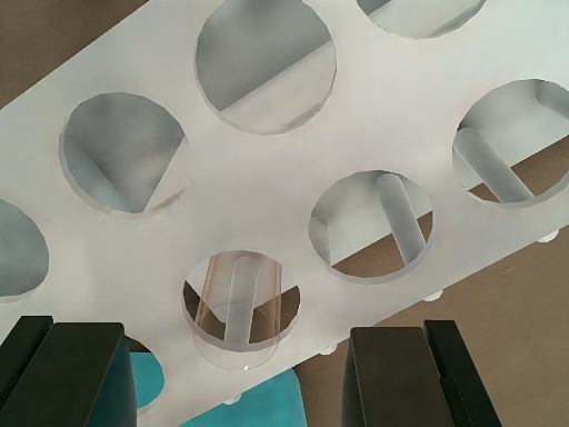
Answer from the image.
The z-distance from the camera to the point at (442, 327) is 88 mm.
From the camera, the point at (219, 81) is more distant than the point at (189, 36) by 90 mm.
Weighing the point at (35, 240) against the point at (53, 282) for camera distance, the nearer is the point at (53, 282).
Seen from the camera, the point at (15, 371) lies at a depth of 77 mm.
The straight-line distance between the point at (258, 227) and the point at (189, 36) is 34 mm.
